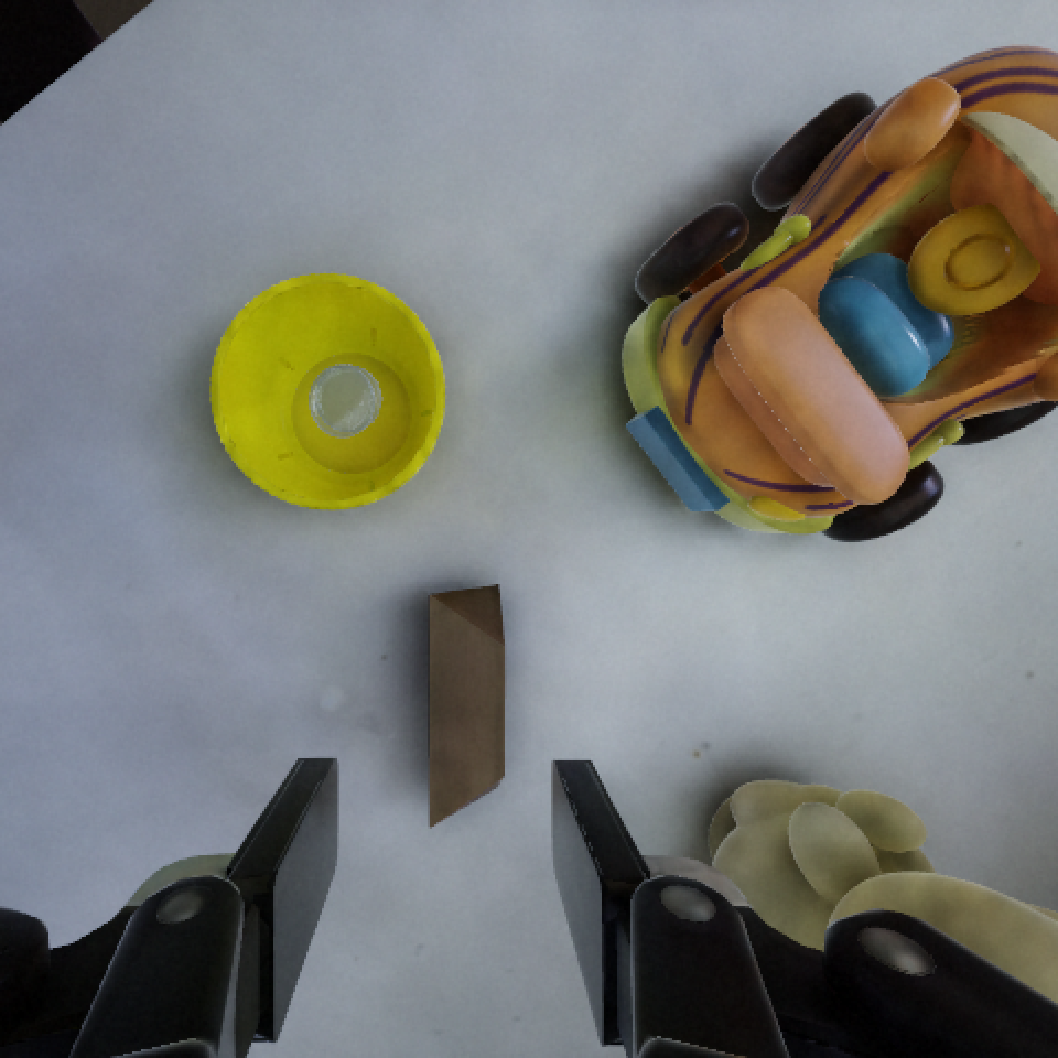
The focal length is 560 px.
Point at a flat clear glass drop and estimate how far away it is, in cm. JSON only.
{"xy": [349, 411], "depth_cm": 15.5}
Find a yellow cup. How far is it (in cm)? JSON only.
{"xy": [406, 364], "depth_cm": 16.6}
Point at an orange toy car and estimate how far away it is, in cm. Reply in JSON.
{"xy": [1023, 181], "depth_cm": 10.3}
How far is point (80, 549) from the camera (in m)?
0.17
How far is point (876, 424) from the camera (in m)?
0.11
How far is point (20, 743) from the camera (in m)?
0.18
